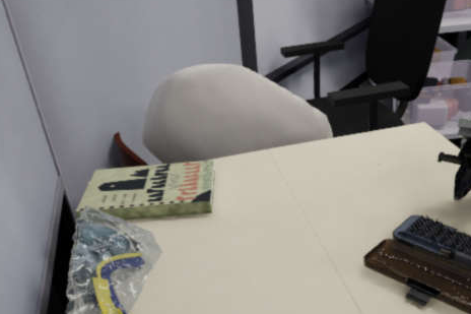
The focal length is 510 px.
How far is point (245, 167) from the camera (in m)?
1.126
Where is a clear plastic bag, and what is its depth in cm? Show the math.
Location: (103, 269)
Edges: (69, 268), (134, 303)
Span in the image = √((134 - 69)² + (303 - 268)²) = 74 px
True span ≈ 11.0 cm
Distance = focal length × true span / span in the image = 510 × 11.0 / 74 = 75.8 cm
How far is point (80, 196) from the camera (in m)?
1.357
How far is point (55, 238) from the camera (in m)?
1.079
